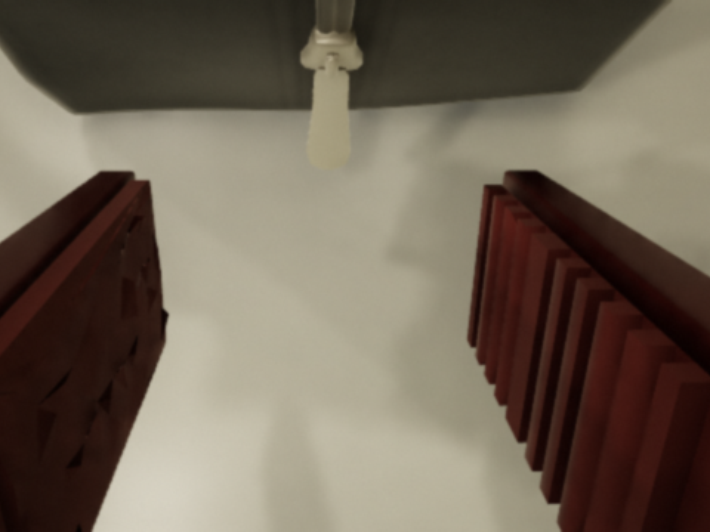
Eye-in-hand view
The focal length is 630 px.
Has point column 45, row 45 got more than 20 cm of space between it and the camera? Return a boolean.
False
Which one is more in the foreground, point column 469, row 73 or point column 159, row 314?
Point column 159, row 314
what depth is point column 512, row 64 at
Give it in cm.
11.8 cm
Give the depth of point column 478, row 79 relative to the camera. Give it in cm.
12.4 cm
the depth at point column 243, row 73 in cm?
11.1 cm
Looking at this photo, what's the depth of point column 107, row 80 in cm?
11.5 cm
